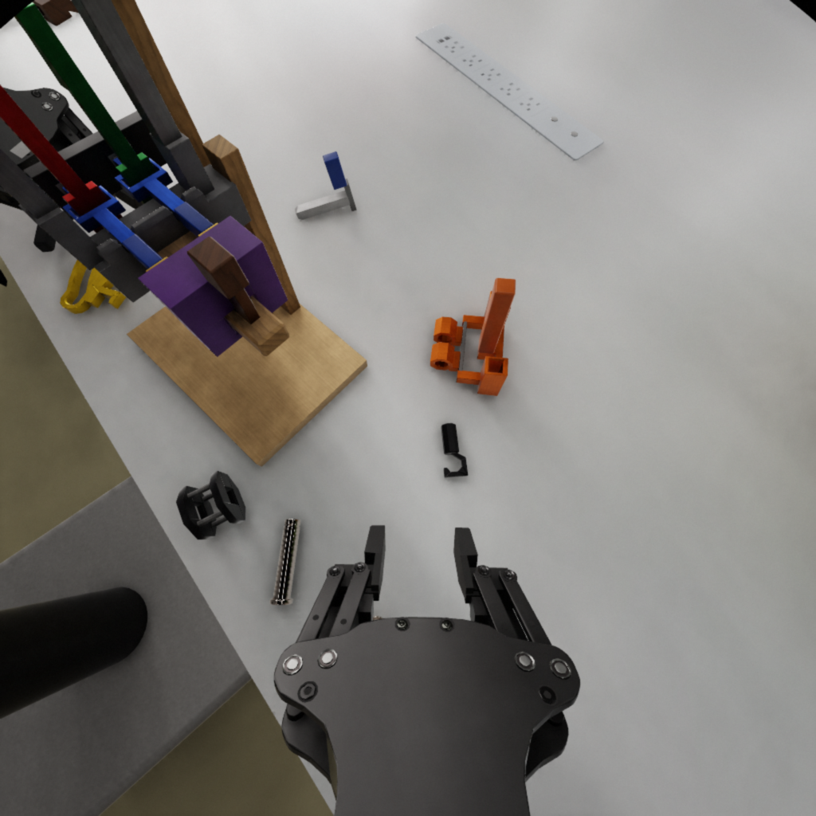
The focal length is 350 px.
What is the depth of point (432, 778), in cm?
8.1
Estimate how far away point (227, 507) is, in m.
0.242
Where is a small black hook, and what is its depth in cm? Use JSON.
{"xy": [448, 433], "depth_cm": 29.2}
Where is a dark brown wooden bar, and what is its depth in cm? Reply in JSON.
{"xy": [208, 255], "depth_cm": 14.1}
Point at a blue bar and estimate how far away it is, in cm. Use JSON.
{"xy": [179, 207], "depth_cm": 18.1}
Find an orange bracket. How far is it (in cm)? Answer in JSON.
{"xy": [447, 328], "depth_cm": 31.6}
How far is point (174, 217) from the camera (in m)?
0.186
